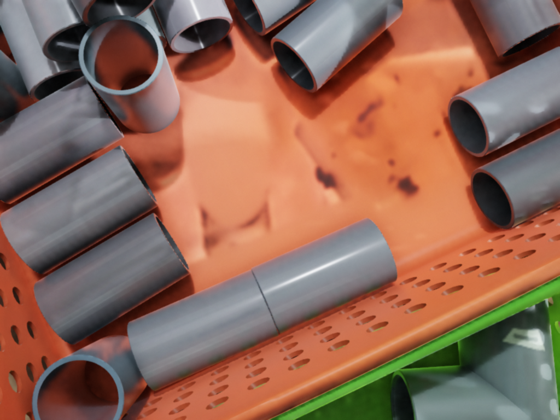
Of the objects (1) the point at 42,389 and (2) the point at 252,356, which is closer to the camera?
(1) the point at 42,389

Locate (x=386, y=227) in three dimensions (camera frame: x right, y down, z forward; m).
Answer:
(0.051, 0.008, 0.256)

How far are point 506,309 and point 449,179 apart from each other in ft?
0.338

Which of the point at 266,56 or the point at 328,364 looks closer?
the point at 328,364

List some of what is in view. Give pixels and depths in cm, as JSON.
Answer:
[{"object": "grey short pipe", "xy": [153, 109], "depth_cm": 22.2}]

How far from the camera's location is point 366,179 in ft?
0.845

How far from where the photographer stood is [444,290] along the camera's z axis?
190mm

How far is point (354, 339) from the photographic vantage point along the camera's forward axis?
179mm

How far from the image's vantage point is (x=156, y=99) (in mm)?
214

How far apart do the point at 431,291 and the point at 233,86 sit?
0.133 m

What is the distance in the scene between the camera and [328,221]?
254 millimetres

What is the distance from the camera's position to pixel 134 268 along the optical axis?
215 millimetres

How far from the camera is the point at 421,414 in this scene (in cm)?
21.1

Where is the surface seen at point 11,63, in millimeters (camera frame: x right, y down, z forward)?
(-111, -61, 222)

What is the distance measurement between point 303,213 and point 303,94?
2.26 inches

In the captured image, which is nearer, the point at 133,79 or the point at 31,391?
the point at 31,391

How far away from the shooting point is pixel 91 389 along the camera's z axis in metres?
0.237

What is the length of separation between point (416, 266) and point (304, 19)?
4.83 inches
